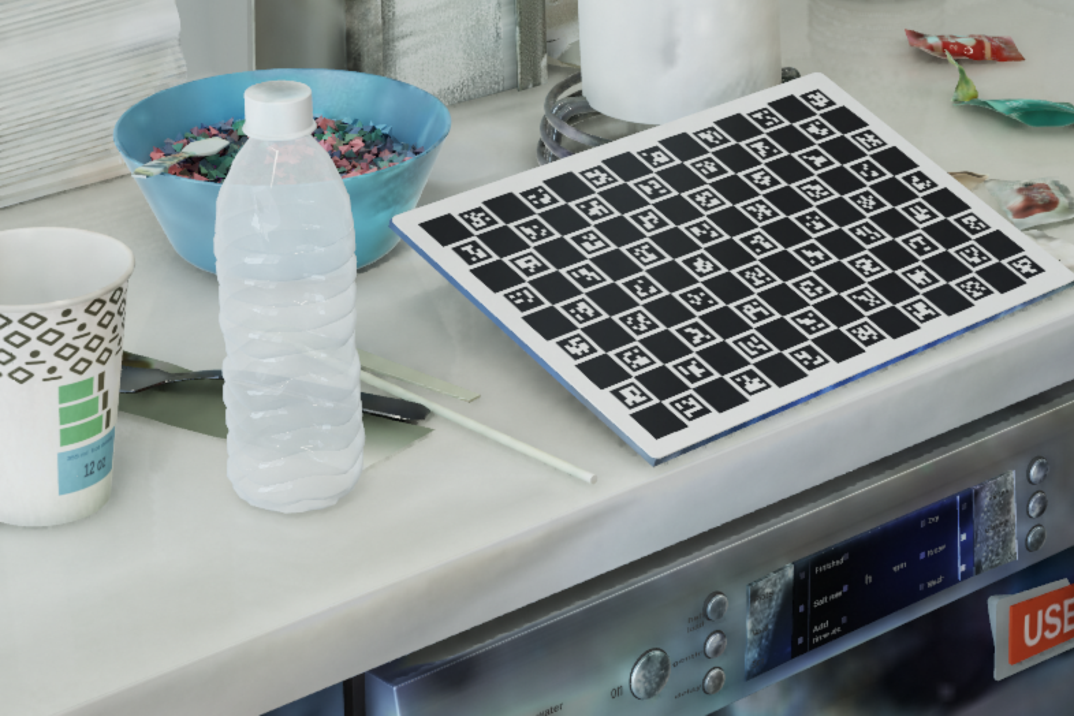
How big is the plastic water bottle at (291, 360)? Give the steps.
Physical size: about 19.6 cm
Edges: (275, 80), (300, 512)
Apparent size = sqrt((300 - 275)^2 + (512 - 80)^2) = 433 px
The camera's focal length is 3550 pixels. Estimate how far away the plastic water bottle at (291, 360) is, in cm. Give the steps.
Distance = focal length * physical size / apparent size = 3550 * 19.6 / 433 = 160.7 cm
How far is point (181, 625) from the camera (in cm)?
149.5
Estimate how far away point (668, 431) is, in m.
1.658
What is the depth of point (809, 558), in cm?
171.4
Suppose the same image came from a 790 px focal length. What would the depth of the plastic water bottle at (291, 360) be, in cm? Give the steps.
Distance = focal length * physical size / apparent size = 790 * 19.6 / 433 = 35.8 cm
